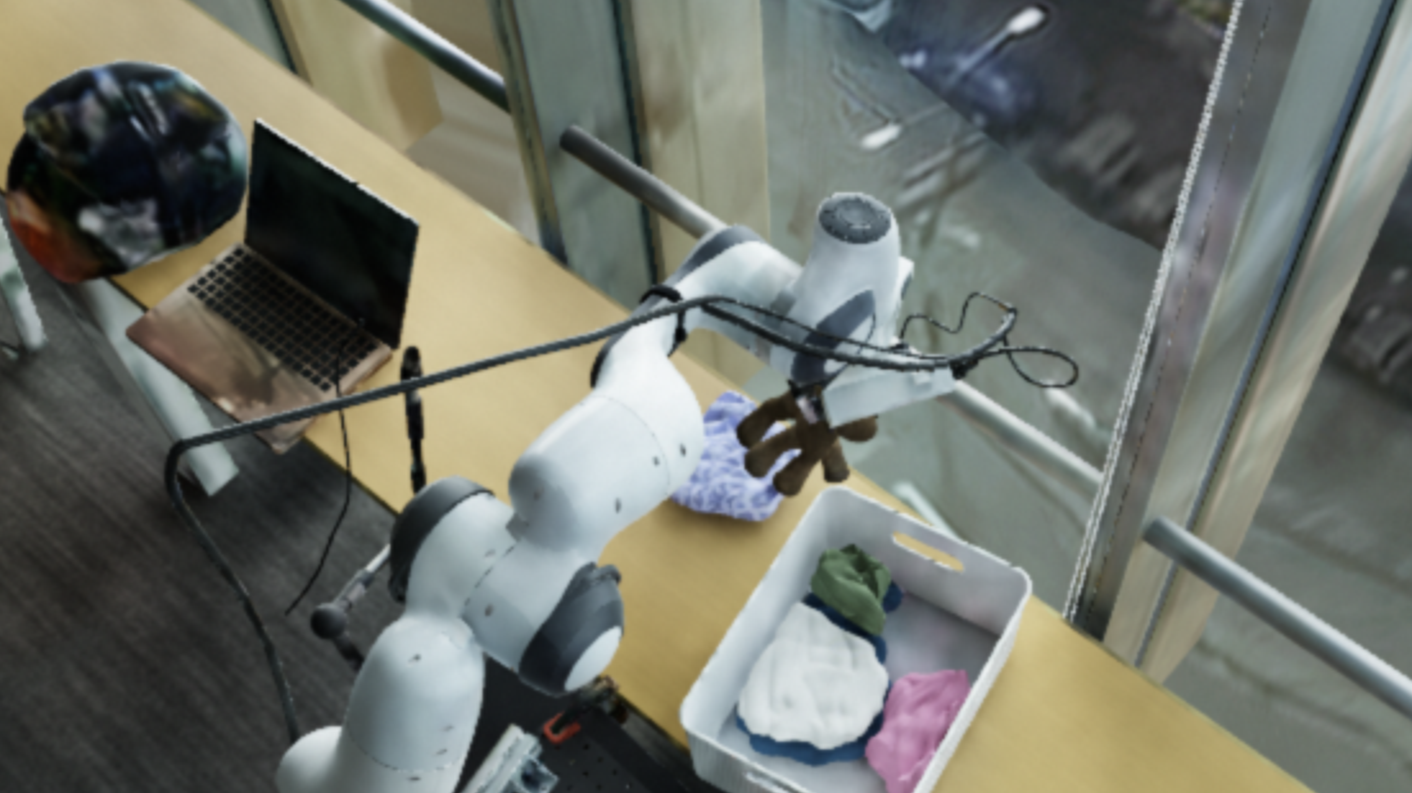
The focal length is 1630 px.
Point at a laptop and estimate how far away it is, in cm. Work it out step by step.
Pixel: (229, 342)
Endpoints: (216, 407), (359, 184)
Apparent span = √((359 − 216)² + (407 − 184)²) = 265 px
Physical span ≈ 37.3 cm
Distance = focal length × physical span / apparent span = 1630 × 37.3 / 265 = 229.4 cm
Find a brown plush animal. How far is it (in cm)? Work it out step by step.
Pixel: (756, 432)
Endpoints: (737, 426), (846, 462)
Apparent span = √((846 − 737)² + (462 − 426)²) = 115 px
Physical span ≈ 13.9 cm
Distance = focal length × physical span / apparent span = 1630 × 13.9 / 115 = 197.0 cm
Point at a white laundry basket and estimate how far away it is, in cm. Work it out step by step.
Pixel: (966, 604)
Endpoints: (744, 608), (964, 732)
Apparent span = √((964 − 744)² + (732 − 608)²) = 253 px
Physical span ≈ 30.4 cm
Distance = focal length × physical span / apparent span = 1630 × 30.4 / 253 = 195.9 cm
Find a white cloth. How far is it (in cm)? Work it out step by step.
Pixel: (835, 694)
Endpoints: (760, 655), (870, 725)
Apparent span = √((870 − 760)² + (725 − 655)²) = 130 px
Physical span ≈ 16.4 cm
Distance = focal length × physical span / apparent span = 1630 × 16.4 / 130 = 205.6 cm
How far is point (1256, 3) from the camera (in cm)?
127.9
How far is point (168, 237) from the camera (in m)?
2.394
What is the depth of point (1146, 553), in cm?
204.4
